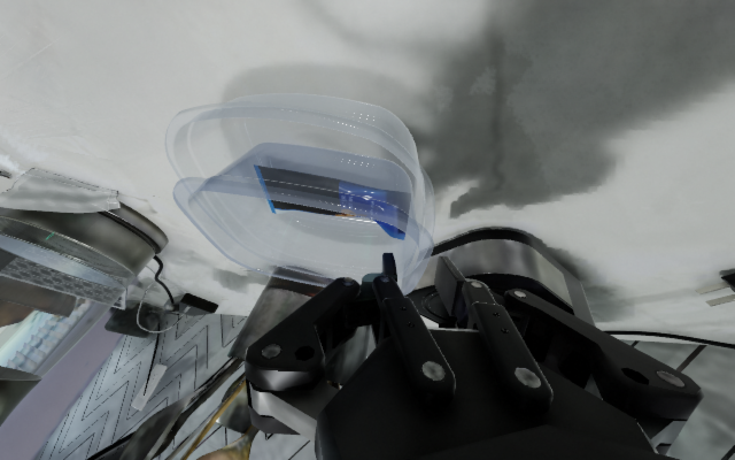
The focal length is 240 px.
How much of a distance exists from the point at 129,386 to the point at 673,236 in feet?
4.48

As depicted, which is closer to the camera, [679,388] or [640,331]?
[679,388]

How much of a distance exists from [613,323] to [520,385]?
15.35 inches

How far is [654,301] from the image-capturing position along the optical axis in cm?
25.4

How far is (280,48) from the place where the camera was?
0.418 feet

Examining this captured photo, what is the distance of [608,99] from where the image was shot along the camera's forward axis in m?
0.12

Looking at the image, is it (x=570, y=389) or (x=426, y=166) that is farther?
(x=426, y=166)

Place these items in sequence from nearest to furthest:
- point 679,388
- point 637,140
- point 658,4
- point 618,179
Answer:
1. point 679,388
2. point 658,4
3. point 637,140
4. point 618,179

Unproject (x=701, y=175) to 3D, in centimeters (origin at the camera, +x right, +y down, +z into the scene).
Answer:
(19.4, -3.2, 13.9)

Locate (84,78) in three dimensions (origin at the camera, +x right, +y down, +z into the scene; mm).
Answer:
(-197, -105, 166)

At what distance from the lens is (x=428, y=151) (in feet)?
0.53

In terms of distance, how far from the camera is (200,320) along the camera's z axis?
0.88 metres

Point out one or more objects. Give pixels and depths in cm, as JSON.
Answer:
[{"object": "black power strip", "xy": [186, 300], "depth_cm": 64.8}]

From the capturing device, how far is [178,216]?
305 mm

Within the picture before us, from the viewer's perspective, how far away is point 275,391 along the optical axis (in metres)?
0.07

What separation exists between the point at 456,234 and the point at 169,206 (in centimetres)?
33.2

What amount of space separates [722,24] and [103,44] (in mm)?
302

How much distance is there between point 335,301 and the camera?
0.325 feet
